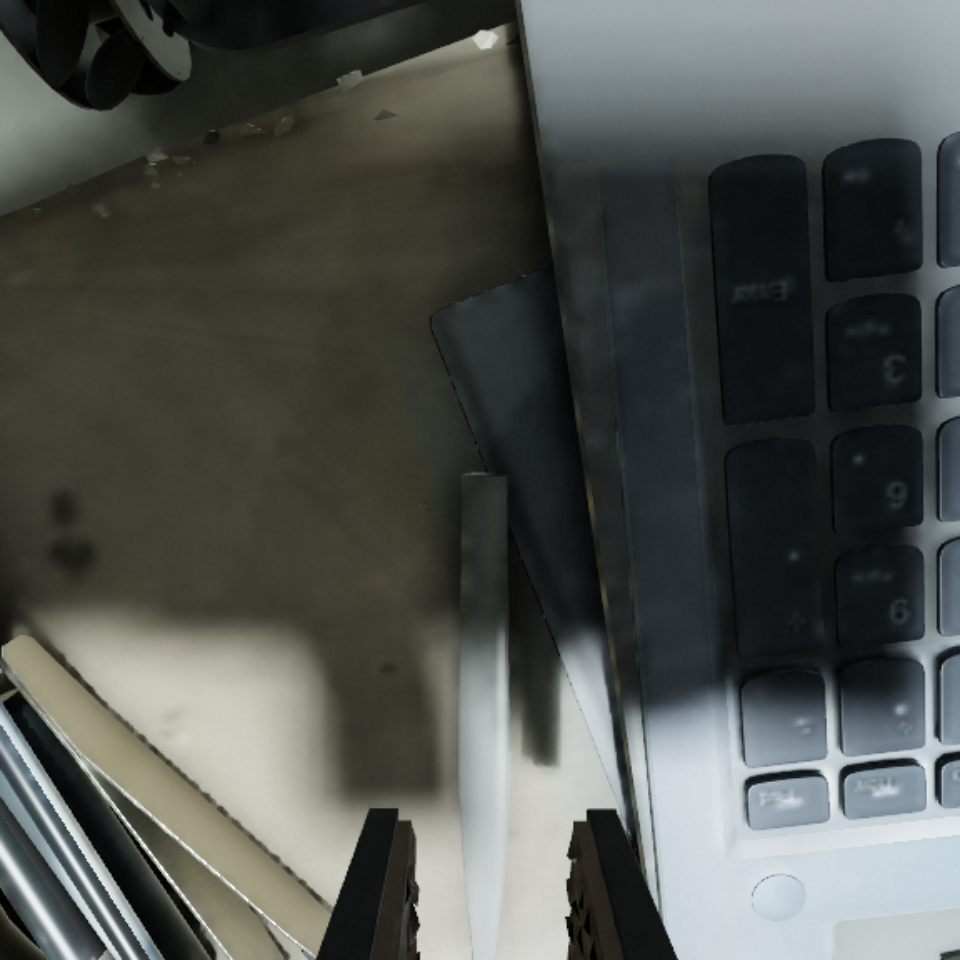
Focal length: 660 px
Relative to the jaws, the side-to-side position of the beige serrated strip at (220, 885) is 52 millimetres to the left.
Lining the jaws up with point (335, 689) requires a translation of 29 millimetres to the left and 15 millimetres up.
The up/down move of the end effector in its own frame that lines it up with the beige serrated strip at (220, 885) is 24 millimetres down.
